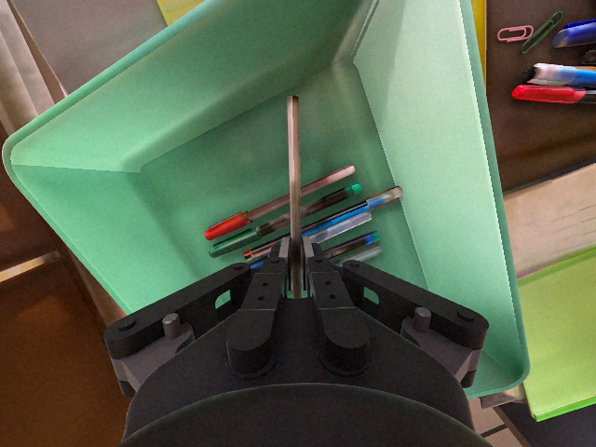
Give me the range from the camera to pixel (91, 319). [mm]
Its depth is about 888mm.
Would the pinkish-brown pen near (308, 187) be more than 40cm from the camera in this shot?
no
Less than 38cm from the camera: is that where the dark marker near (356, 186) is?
yes
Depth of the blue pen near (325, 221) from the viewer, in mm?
The camera is 183mm from the blue pen near (325, 221).
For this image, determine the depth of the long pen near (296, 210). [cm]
About 14.7cm from the camera.
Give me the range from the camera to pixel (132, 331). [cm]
6.9cm or so.
